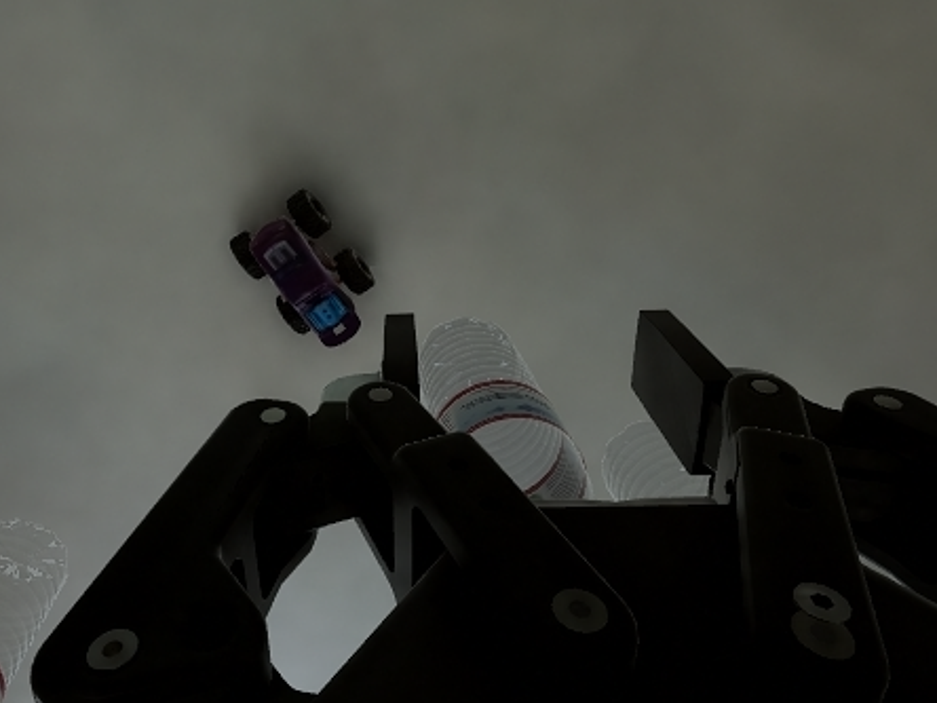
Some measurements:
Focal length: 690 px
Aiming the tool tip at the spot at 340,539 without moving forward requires three inches left and ten inches down.
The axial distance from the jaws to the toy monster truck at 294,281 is seven inches.
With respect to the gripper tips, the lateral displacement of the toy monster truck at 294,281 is three inches left.
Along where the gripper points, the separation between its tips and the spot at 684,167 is nine inches.
